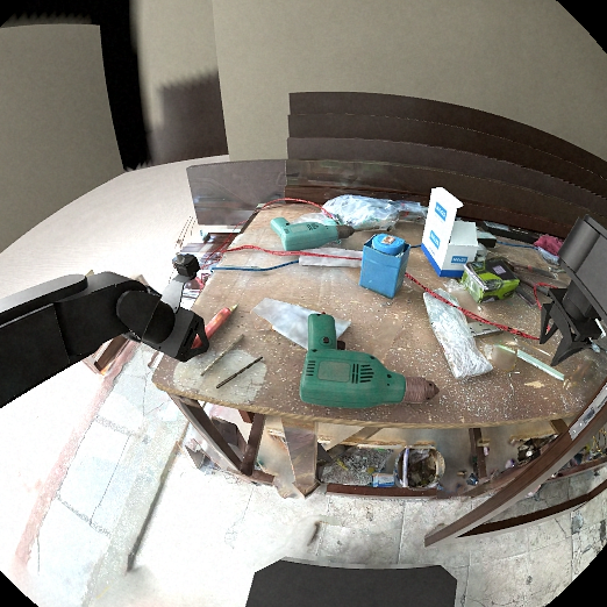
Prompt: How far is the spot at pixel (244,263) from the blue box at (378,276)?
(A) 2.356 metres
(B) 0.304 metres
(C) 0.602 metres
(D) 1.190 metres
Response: (B) 0.304 metres

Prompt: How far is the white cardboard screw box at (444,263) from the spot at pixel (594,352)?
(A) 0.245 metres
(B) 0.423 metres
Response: (B) 0.423 metres

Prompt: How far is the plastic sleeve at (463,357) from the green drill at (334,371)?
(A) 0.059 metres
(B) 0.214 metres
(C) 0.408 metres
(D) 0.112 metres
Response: (B) 0.214 metres

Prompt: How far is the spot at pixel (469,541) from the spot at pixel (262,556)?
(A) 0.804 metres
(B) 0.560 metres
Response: (A) 0.804 metres

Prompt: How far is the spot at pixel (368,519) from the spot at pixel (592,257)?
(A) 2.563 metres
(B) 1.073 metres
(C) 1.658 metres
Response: (B) 1.073 metres

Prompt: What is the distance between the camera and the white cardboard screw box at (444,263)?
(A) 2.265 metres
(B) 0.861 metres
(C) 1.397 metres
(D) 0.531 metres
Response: (D) 0.531 metres

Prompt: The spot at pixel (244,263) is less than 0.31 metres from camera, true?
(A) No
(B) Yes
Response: (A) No

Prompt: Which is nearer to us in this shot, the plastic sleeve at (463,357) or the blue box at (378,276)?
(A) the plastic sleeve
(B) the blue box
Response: (A) the plastic sleeve

